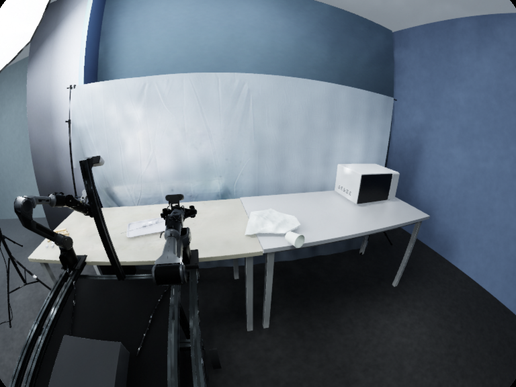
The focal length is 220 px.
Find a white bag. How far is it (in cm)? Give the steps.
Position in the image: (282, 224)
Endpoints: (248, 221), (298, 221)
Size in the image = 298 - 248 = 50 px
Actual size: about 29.0 cm
Distance from the camera = focal length * actual size / size in the image = 220 * 29.0 / 50 = 127.6 cm
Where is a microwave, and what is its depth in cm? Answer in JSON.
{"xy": [371, 189], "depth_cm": 151.8}
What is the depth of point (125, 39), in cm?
149.3
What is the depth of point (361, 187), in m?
1.480
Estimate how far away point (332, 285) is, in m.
1.738
